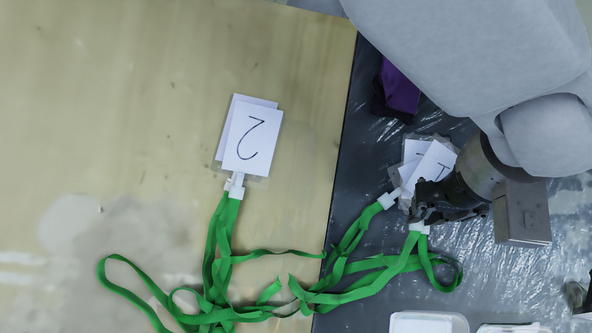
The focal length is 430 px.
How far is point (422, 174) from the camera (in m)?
0.64
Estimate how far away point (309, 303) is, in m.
0.64
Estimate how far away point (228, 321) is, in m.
0.60
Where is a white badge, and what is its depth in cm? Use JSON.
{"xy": [255, 161], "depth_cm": 63.4}
